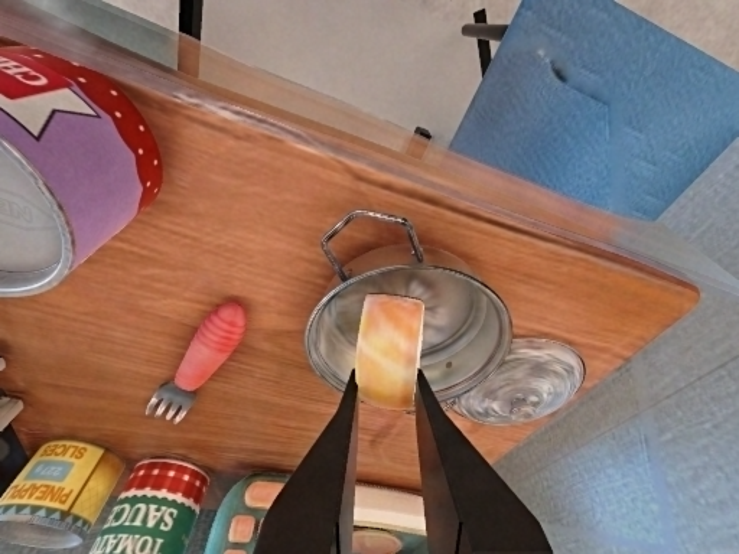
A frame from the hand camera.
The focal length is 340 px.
Question: Could you estimate how far the yellow pineapple can seen at [87, 468] is from the camera? Tell me briefly.
Answer: Maybe 269 millimetres.

Question: How far back from the lens is the utensil seen at [210, 351]? Answer in a sentence.
Answer: It's about 190 millimetres away.

Question: What distance separates the yellow pineapple can seen at [87, 468] from the utensil seen at [210, 351]? Answer in a sentence.
Answer: The distance is about 190 millimetres.

Question: how far apart the spot at pixel [273, 254] and the spot at pixel [508, 518]
Tell me briefly.
Answer: Around 138 millimetres, point to point.

Question: Check which of the spot at pixel [427, 336] and the spot at pixel [273, 254] is farther from the camera. Tell me briefly.
Answer: Looks like the spot at pixel [427, 336].

Question: Estimate the true distance between the spot at pixel [145, 279] and the spot at pixel [305, 292]. Tell me briefly.
Answer: 84 millimetres or so.

Question: Depth-wise, how much farther is the spot at pixel [282, 248] than the spot at pixel [508, 518]? Tell me briefly.
Answer: About 75 millimetres.

